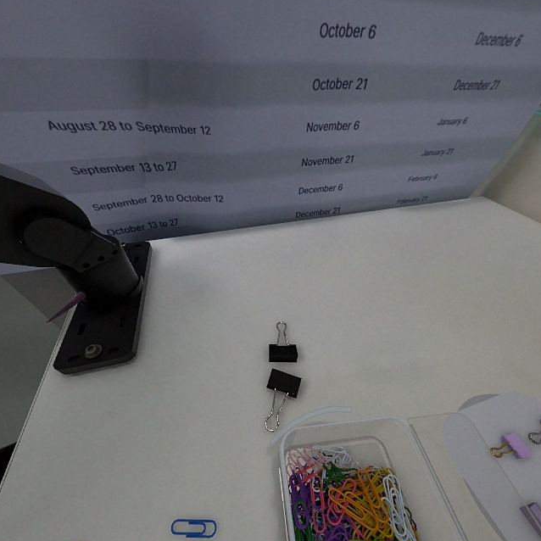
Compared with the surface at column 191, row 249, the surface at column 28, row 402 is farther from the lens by 0.487 meters.
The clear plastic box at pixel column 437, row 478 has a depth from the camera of 0.125 meters.
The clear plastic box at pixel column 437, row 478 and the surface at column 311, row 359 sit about 0.122 meters from each other.
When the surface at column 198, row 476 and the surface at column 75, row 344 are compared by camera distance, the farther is the surface at column 75, row 344.
